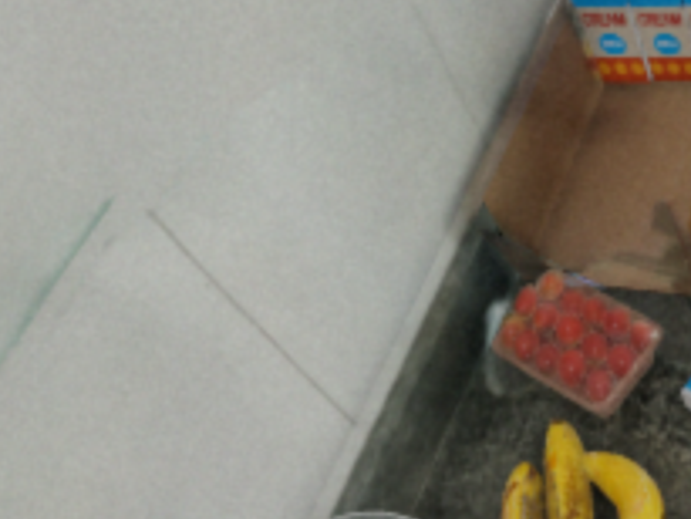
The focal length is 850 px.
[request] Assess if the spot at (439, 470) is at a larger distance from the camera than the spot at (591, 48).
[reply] No.
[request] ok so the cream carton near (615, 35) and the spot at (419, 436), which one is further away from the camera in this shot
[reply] The cream carton near (615, 35).
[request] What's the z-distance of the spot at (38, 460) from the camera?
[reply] 452 mm.
